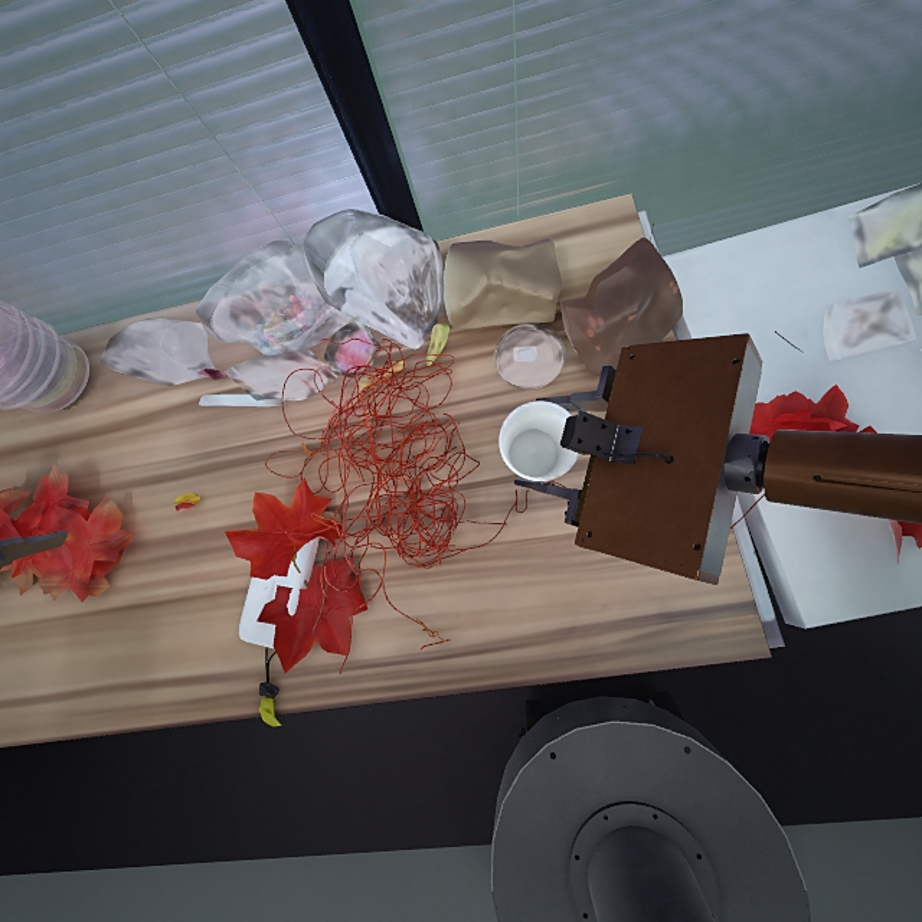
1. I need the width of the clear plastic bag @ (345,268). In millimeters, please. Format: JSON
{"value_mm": 128}
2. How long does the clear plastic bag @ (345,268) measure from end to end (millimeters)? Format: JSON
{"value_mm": 189}
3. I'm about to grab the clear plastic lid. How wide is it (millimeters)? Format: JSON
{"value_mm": 93}
